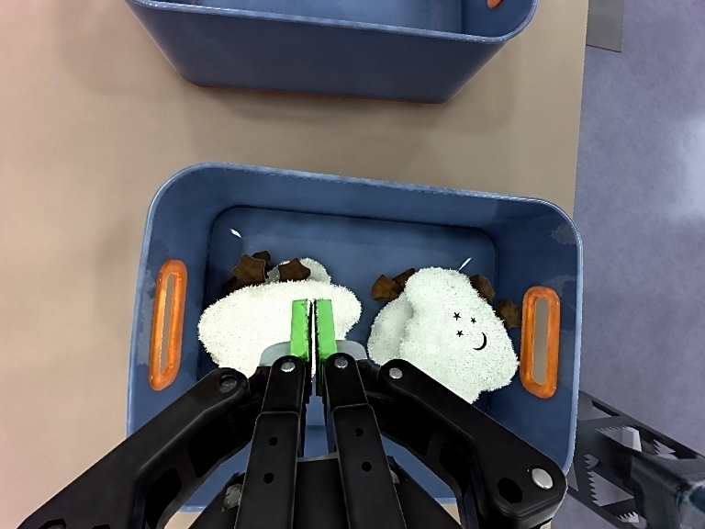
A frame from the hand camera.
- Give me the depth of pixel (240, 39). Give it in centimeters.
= 21.6
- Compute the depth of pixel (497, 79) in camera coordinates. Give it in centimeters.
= 31.9
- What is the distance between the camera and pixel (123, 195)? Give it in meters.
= 0.268
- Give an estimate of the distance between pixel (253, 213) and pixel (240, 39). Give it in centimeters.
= 12.2
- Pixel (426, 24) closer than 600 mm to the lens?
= yes
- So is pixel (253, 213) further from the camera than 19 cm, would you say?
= yes
